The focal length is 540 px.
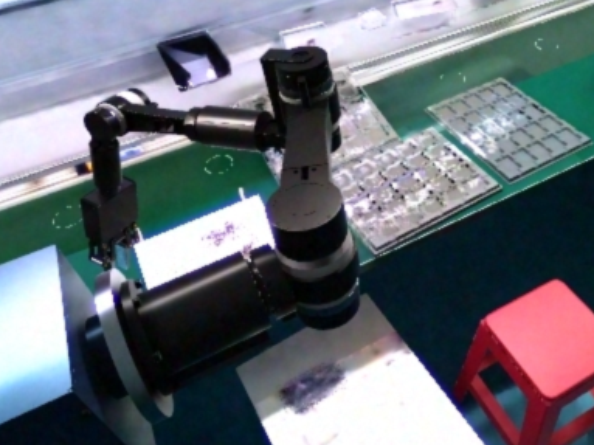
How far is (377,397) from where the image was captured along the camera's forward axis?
1.35 metres

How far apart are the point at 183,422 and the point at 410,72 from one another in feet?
4.37

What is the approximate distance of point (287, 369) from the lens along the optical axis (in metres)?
1.45

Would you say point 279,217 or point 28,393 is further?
point 279,217

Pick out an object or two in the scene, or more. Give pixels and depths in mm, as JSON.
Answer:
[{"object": "red stool", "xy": [540, 351], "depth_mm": 1270}, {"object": "grey compartment tray", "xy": [512, 137], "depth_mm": 1371}, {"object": "rings", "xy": [303, 388], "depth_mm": 1405}]

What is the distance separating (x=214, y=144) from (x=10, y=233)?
81.5 cm

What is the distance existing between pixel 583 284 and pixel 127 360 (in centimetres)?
181.2

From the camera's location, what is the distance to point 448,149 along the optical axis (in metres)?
1.36

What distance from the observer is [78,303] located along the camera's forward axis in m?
0.59

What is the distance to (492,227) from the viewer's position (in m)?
2.13

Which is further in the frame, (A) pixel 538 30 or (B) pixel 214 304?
(A) pixel 538 30

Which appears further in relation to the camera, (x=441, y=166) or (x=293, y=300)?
(x=441, y=166)

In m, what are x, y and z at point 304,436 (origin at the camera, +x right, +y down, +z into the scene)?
(0.027, 0.502, 1.328)

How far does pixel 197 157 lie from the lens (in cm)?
153.7

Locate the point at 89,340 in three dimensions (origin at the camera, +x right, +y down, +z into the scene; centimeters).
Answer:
(-19.8, 11.2, 57.2)

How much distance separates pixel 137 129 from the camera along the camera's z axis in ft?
3.12

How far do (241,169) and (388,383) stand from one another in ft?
2.21

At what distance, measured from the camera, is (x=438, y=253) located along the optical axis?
2.09 meters
